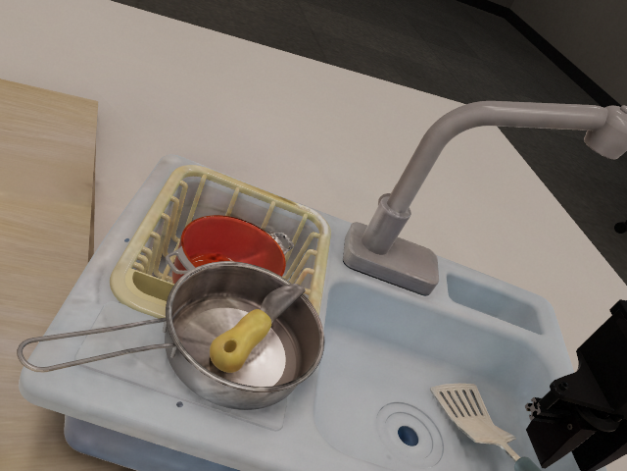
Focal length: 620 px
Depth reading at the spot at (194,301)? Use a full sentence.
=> The distance from the camera to the spot at (194,301) comes out to 409 millimetres.
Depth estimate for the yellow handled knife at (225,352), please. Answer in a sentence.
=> The photo places the yellow handled knife at (225,352) at a depth of 364 millimetres.
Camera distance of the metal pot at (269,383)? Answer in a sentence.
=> Measured from the camera, the metal pot at (269,383) is 385 millimetres away.
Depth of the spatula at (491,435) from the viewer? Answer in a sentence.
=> The spatula at (491,435) lies at roughly 485 millimetres from the camera.
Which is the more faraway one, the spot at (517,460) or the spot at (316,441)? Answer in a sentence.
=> Between the spot at (316,441) and the spot at (517,460), the one that lies farther from the camera is the spot at (517,460).
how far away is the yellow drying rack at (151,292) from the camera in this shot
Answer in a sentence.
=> The yellow drying rack at (151,292) sits 423 millimetres from the camera.
